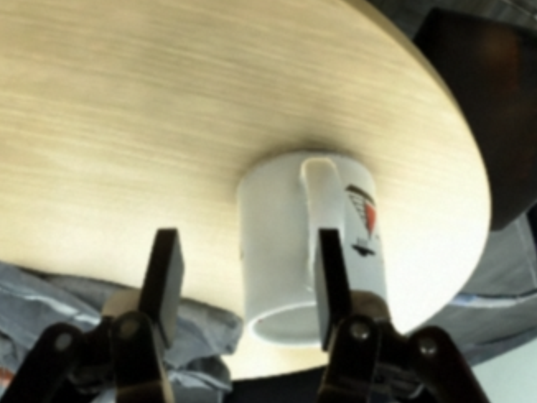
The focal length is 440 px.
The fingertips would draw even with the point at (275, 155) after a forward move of 121 millimeters.
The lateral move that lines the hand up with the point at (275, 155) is 13 millimeters right.
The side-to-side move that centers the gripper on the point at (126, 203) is 100 millimeters left.
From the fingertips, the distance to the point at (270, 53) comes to 110 millimeters.
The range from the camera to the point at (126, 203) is 325 millimeters.
